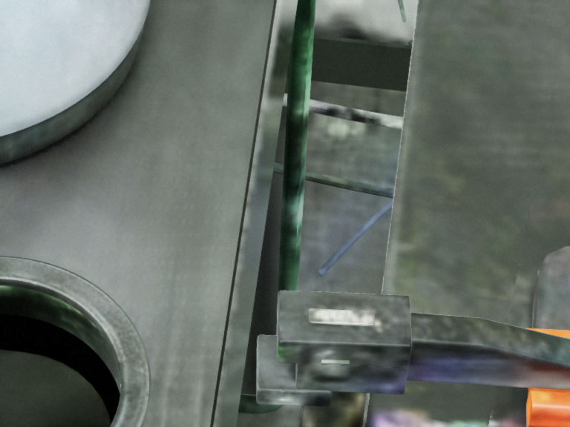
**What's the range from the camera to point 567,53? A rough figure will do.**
71 centimetres

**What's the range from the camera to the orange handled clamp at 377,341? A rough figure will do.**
59 centimetres

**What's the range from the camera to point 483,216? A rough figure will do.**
67 centimetres

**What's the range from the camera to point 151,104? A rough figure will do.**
70 centimetres

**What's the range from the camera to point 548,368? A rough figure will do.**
60 centimetres

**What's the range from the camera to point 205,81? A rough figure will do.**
71 centimetres

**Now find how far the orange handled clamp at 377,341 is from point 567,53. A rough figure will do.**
16 centimetres

